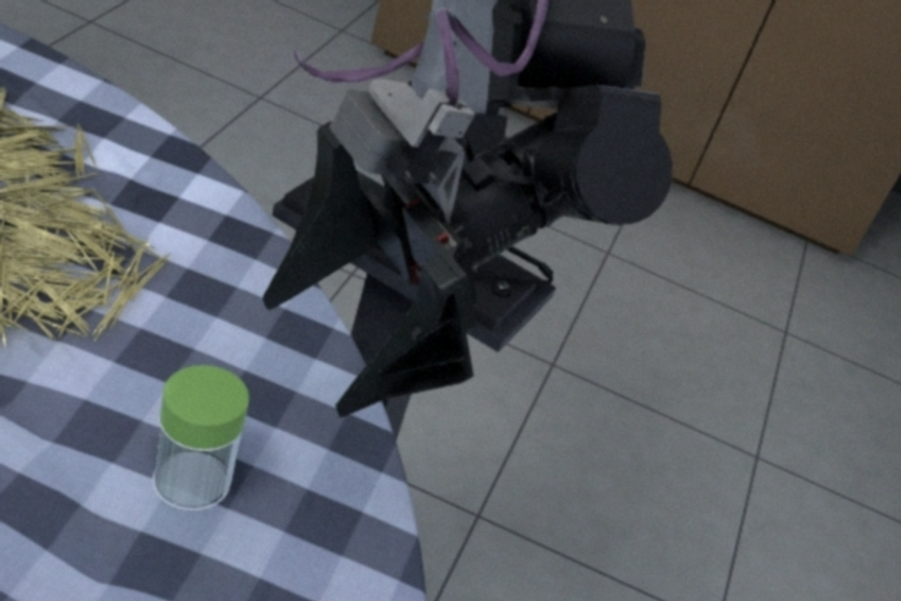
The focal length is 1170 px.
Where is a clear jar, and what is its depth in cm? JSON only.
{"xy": [197, 487], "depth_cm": 72.0}
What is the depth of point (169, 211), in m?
0.938
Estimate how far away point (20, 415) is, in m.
0.747
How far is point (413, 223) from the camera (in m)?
0.626
